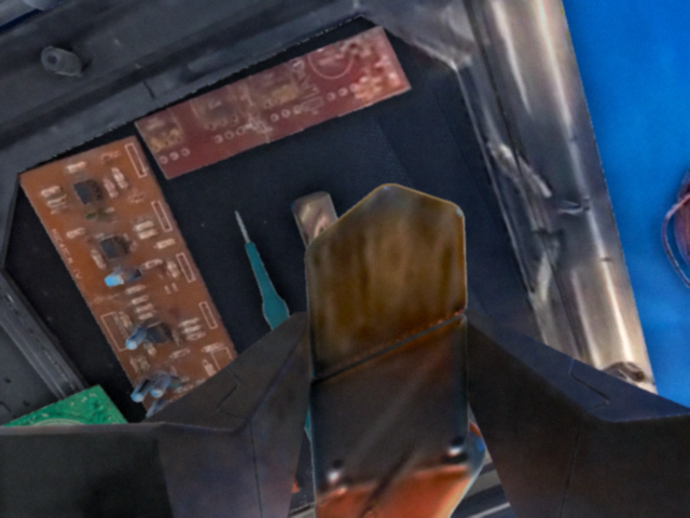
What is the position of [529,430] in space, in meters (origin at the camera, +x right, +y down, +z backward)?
(0.032, 0.029, -0.073)

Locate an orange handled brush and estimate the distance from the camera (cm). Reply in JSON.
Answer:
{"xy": [387, 294], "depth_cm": 9.9}

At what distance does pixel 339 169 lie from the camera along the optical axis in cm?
18.7

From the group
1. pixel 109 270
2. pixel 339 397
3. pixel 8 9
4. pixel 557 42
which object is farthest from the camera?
pixel 109 270

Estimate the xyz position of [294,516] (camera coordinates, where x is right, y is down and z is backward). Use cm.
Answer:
(-2.8, 14.4, -24.0)

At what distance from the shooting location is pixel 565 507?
65mm

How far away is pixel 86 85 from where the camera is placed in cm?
17.0

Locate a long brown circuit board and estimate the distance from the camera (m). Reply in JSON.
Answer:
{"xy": [150, 283], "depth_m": 0.195}

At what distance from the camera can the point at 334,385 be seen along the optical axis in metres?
0.099

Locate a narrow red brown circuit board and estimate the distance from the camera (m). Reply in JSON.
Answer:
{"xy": [250, 109], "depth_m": 0.175}

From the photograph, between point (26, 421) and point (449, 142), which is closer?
point (449, 142)

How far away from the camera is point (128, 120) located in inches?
6.82

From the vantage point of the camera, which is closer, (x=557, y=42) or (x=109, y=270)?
(x=557, y=42)

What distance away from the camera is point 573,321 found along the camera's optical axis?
216 mm

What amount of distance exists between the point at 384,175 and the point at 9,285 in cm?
17.3

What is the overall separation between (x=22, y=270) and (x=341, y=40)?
0.171 meters

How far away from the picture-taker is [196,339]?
0.671 feet

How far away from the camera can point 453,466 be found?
0.099m

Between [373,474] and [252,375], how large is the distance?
46 millimetres

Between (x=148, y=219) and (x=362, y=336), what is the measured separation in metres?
0.129
